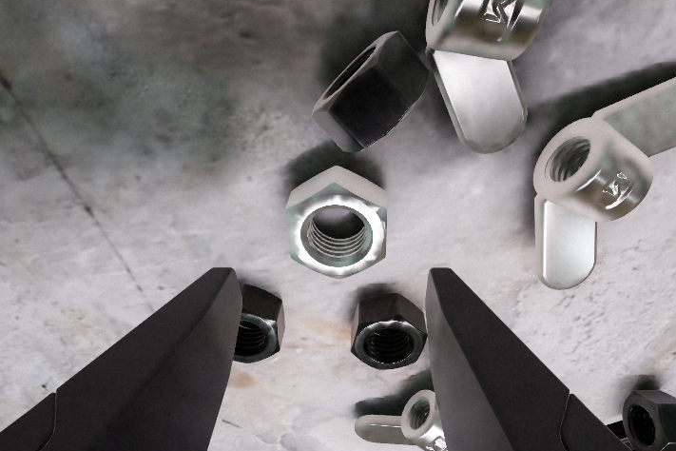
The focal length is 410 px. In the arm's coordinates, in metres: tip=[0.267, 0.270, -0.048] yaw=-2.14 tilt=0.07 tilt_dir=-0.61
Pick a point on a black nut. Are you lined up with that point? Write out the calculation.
Black nut: at (367, 80)
Spot straight below the gripper: (340, 217)
Gap right in the picture ≈ 0.008 m
Gap up in the picture ≈ 0.038 m
Picture right, in the arm's axes = (cos(yaw), sin(yaw)) = (cos(-2.14), sin(-2.14)) = (-0.539, -0.842)
Picture up, in the arm's axes = (-sin(yaw), cos(yaw)) = (0.842, -0.539)
Move = gap right · picture right + gap up · picture up = 0.008 · (-0.539, -0.842) + 0.038 · (0.842, -0.539) = (0.028, -0.027) m
Target = tip + move = (0.267, 0.270) + (0.028, -0.027) = (0.295, 0.243) m
Length of the move = √(0.028² + (-0.027)²) = 0.039 m
Lined up (within 0.02 m)? 0.039 ≥ 0.02, so no
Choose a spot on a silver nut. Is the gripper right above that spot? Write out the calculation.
Silver nut: at (367, 245)
Spot straight below the gripper: (340, 217)
Gap right in the picture ≈ 0.008 m
Gap up in the picture ≈ -0.001 m
Picture right, in the arm's axes = (cos(yaw), sin(yaw)) = (cos(-2.14), sin(-2.14)) = (-0.539, -0.842)
Picture up, in the arm's axes = (-sin(yaw), cos(yaw)) = (0.842, -0.539)
Move = gap right · picture right + gap up · picture up = 0.008 · (-0.539, -0.842) + (-0.001) · (0.842, -0.539) = (-0.005, -0.006) m
Target = tip + move = (0.267, 0.270) + (-0.005, -0.006) = (0.262, 0.264) m
Length of the move = √((-0.005)² + (-0.006)²) = 0.008 m
Lined up (within 0.02 m)? 0.008 < 0.02, so yes
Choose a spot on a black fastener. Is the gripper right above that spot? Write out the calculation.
Black fastener: at (669, 433)
Spot straight below the gripper: (340, 217)
Gap right in the picture ≈ 0.105 m
Gap up in the picture ≈ -0.069 m
Picture right, in the arm's axes = (cos(yaw), sin(yaw)) = (cos(-2.14), sin(-2.14)) = (-0.539, -0.842)
Picture up, in the arm's axes = (-sin(yaw), cos(yaw)) = (0.842, -0.539)
Move = gap right · picture right + gap up · picture up = 0.105 · (-0.539, -0.842) + (-0.069) · (0.842, -0.539) = (-0.115, -0.051) m
Target = tip + move = (0.267, 0.270) + (-0.115, -0.051) = (0.152, 0.219) m
Length of the move = √((-0.115)² + (-0.051)²) = 0.126 m
Lined up (within 0.02 m)? 0.126 ≥ 0.02, so no
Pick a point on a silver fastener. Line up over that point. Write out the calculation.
Silver fastener: at (459, 21)
Spot straight below the gripper: (340, 217)
Gap right in the picture ≈ 0.023 m
Gap up in the picture ≈ 0.046 m
Picture right, in the arm's axes = (cos(yaw), sin(yaw)) = (cos(-2.14), sin(-2.14)) = (-0.539, -0.842)
Picture up, in the arm's axes = (-sin(yaw), cos(yaw)) = (0.842, -0.539)
Move = gap right · picture right + gap up · picture up = 0.023 · (-0.539, -0.842) + 0.046 · (0.842, -0.539) = (0.026, -0.044) m
Target = tip + move = (0.267, 0.270) + (0.026, -0.044) = (0.293, 0.226) m
Length of the move = √(0.026² + (-0.044)²) = 0.051 m
Lined up to begin with (within 0.02 m)? 0.051 ≥ 0.02, so no
